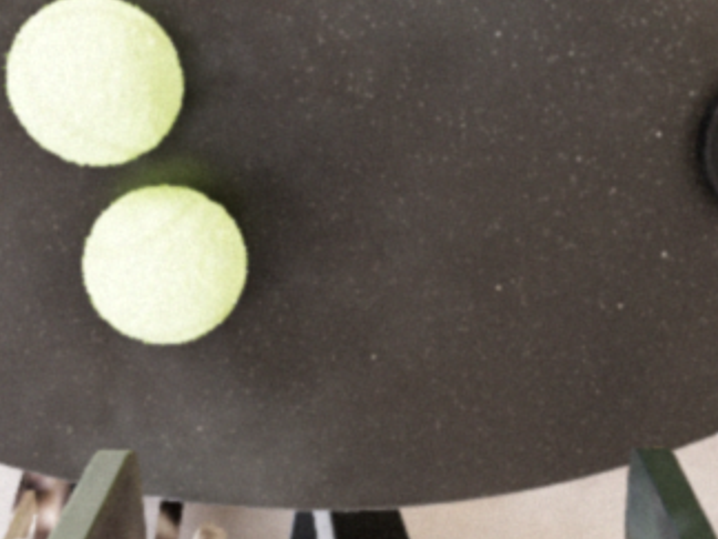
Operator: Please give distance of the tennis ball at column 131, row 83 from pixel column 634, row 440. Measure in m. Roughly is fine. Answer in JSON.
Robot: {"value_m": 0.32}
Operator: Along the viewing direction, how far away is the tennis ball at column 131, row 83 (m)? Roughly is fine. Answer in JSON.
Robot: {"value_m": 0.33}
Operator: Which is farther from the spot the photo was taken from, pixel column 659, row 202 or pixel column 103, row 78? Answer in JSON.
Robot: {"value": "pixel column 659, row 202"}
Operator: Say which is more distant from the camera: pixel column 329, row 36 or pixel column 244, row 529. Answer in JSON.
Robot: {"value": "pixel column 244, row 529"}
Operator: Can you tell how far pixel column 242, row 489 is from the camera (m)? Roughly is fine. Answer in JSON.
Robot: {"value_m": 0.45}
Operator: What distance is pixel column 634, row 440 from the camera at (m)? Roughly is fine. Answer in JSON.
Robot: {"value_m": 0.47}
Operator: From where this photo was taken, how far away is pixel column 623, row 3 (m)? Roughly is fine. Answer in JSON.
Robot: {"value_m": 0.41}
